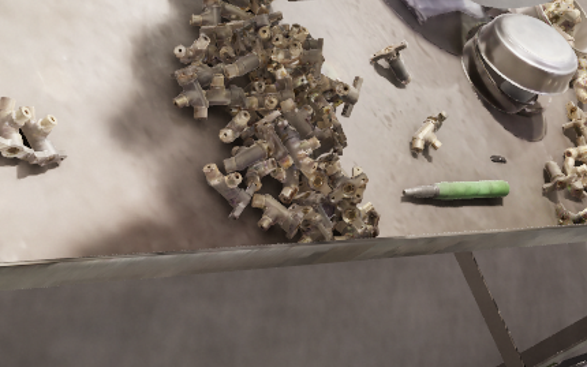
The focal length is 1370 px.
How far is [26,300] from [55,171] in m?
0.945

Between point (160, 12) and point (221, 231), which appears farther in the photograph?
point (160, 12)

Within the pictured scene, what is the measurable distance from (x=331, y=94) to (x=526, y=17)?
358 millimetres

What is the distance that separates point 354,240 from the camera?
1.069m

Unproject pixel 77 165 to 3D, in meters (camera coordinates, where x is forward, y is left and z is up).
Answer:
(0.950, 0.151, 0.012)

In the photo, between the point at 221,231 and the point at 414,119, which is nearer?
the point at 221,231

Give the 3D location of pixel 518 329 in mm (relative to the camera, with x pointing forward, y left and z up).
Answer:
(2617, -429, -279)

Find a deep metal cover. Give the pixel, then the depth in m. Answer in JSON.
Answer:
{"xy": [512, 48], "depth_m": 1.359}

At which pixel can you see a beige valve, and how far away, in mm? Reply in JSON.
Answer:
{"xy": [578, 79], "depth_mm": 1542}

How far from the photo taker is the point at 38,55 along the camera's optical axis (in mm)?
981

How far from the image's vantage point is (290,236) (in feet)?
3.473

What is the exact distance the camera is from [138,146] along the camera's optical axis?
1.003 metres

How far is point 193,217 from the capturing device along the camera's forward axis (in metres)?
1.004

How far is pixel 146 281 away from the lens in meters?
2.014

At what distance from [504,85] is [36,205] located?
2.149 feet

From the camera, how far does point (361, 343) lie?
227.7cm

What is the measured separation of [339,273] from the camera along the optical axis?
233.3cm

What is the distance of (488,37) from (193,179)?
468 millimetres

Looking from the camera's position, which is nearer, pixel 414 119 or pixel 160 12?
pixel 160 12
